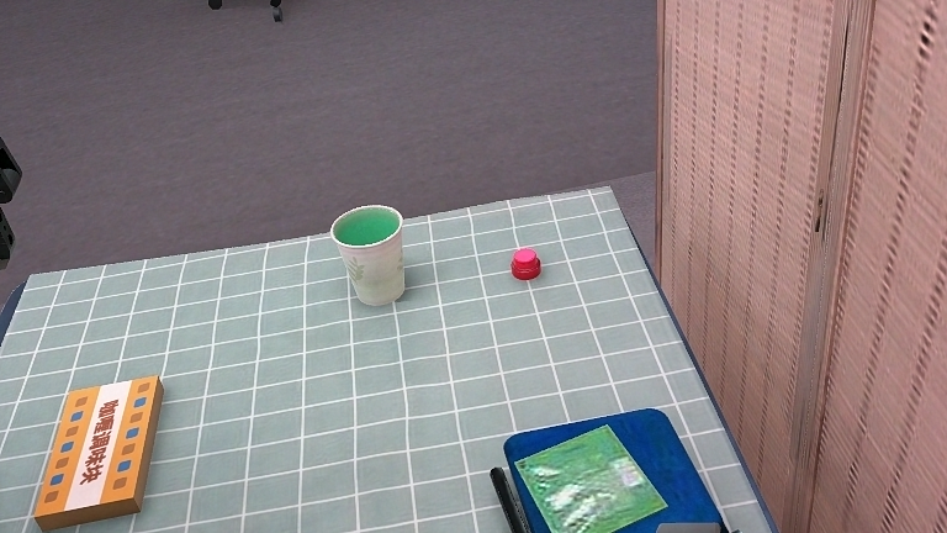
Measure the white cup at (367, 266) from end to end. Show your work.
True span ≈ 10.2 cm
Edge pixels: (366, 206), (368, 304)
Apparent span = √((368 − 366)² + (304 − 206)²) = 98 px
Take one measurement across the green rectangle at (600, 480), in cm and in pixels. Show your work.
True span ≈ 8.5 cm
Edge pixels: (539, 509), (637, 464)
Apparent span = √((637 − 539)² + (509 − 464)²) = 108 px
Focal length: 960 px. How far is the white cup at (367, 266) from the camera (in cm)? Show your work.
Distance from the camera = focal length × true span ÷ apparent span = 960 × 10.2 ÷ 98 = 99.9 cm
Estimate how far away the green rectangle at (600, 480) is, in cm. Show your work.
Distance from the camera = focal length × true span ÷ apparent span = 960 × 8.5 ÷ 108 = 75.6 cm
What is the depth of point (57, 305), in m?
1.07
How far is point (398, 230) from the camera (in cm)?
96.1
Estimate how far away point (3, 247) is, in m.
0.56
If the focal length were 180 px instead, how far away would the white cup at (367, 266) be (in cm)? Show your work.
Distance from the camera = focal length × true span ÷ apparent span = 180 × 10.2 ÷ 98 = 18.7 cm
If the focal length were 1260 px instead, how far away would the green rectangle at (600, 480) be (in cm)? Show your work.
Distance from the camera = focal length × true span ÷ apparent span = 1260 × 8.5 ÷ 108 = 99.2 cm
